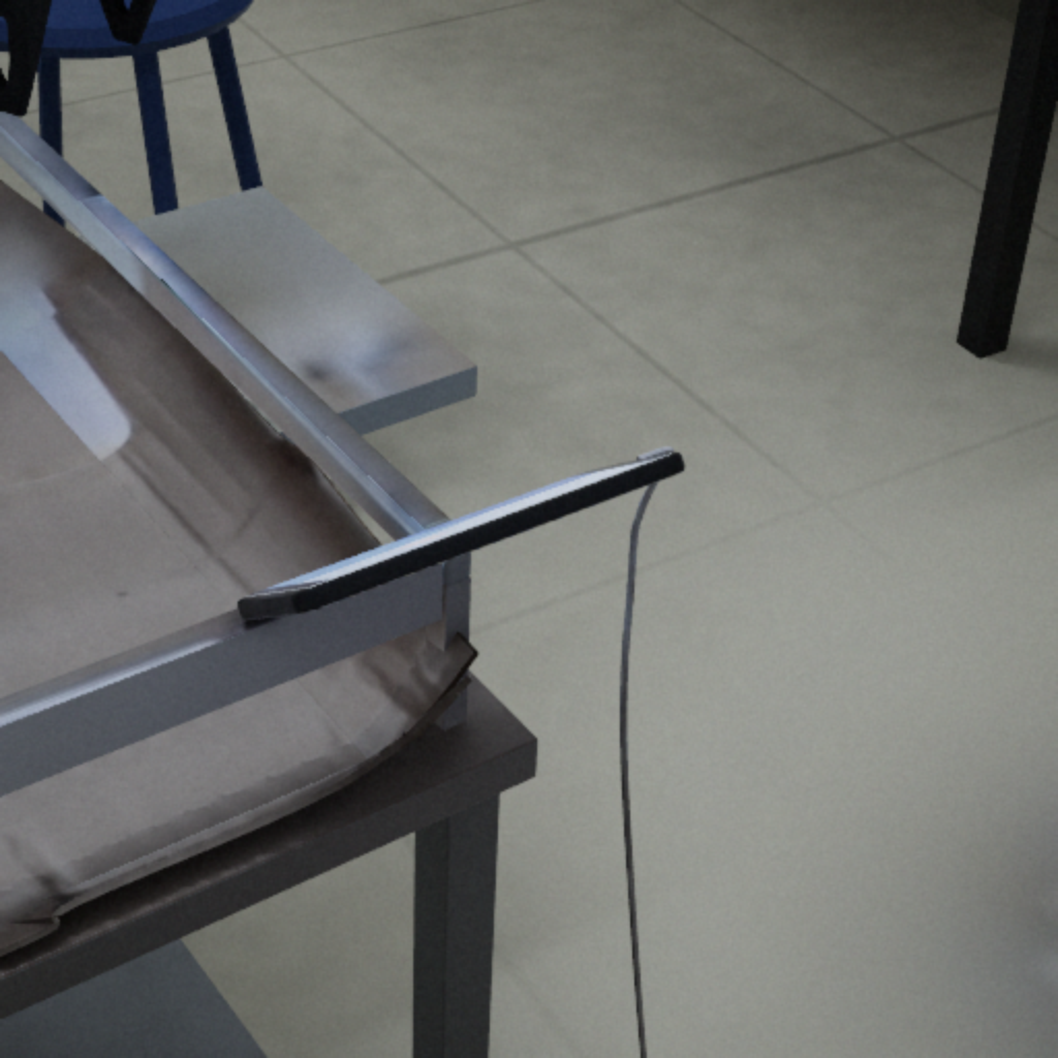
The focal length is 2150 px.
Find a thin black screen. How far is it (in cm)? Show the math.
Pixel: (437, 540)
Edge pixels: (242, 617), (681, 456)
Span in the image = √((681 − 242)² + (617 − 456)²) = 468 px
Actual span ≈ 17.4 cm
Depth = focal length × actual span ÷ span in the image = 2150 × 17.4 ÷ 468 = 79.9 cm
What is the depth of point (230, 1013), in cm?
138.3
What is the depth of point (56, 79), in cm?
229.2
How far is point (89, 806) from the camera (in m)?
0.859
